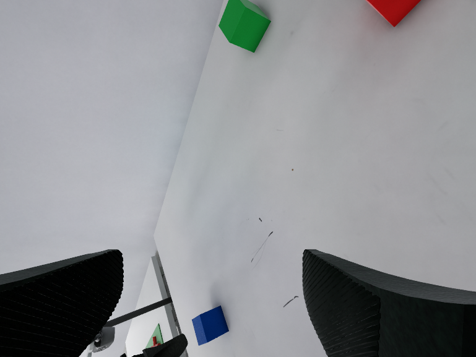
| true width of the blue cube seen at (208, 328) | 6.6 centimeters |
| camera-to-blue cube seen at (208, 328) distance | 43.1 centimeters |
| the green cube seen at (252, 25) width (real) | 6.9 centimeters |
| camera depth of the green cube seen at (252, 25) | 32.2 centimeters |
